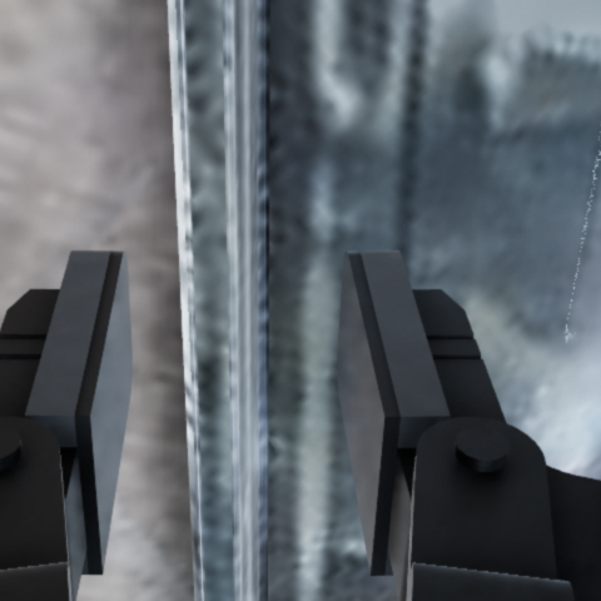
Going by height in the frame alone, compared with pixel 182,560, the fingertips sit higher.
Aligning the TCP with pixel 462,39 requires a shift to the right.
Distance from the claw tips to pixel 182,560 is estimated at 9 cm.
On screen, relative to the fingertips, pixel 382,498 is lower.
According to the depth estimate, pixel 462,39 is 19 cm from the camera.
